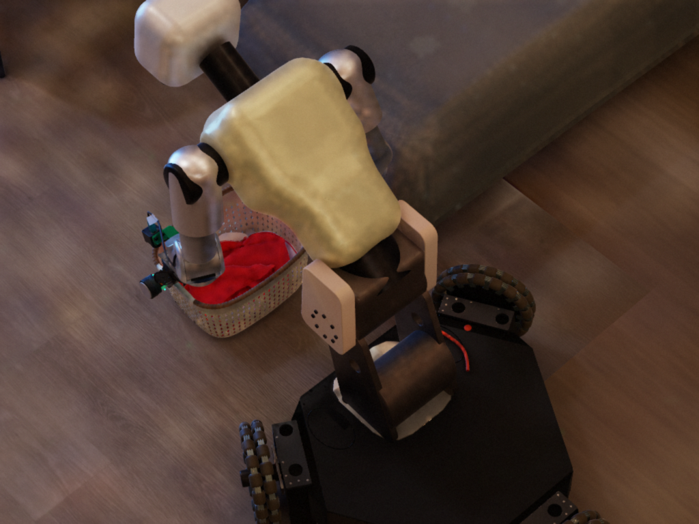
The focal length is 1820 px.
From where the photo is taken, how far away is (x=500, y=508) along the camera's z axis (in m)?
3.200

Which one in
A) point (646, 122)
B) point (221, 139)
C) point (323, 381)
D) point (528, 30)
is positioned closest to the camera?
point (221, 139)

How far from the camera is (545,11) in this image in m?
3.650

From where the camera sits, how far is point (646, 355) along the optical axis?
11.692ft

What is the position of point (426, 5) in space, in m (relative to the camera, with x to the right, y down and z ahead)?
(0.155, -0.517, 3.668)

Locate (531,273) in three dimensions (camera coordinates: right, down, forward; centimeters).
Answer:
(36.9, 2.3, 369.1)

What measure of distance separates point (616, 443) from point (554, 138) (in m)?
0.723

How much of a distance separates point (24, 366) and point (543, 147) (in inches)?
45.84

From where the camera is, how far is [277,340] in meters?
3.604

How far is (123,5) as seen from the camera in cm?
417.8

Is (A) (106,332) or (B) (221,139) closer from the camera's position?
(B) (221,139)

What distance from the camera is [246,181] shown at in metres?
3.021

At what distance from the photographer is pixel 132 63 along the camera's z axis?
13.339 ft

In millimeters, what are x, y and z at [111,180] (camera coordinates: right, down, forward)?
(-505, -173, 3862)

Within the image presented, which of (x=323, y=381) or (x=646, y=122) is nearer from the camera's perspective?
(x=323, y=381)

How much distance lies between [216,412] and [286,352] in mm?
191

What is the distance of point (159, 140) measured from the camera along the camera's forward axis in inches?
154.57

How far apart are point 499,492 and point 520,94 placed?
83.4 cm

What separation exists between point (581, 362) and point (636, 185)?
470 millimetres

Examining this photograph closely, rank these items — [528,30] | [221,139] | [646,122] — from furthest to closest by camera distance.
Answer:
[646,122] > [528,30] > [221,139]

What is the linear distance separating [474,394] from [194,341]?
1.975ft

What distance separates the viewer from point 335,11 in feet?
12.021

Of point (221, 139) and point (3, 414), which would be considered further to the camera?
point (3, 414)
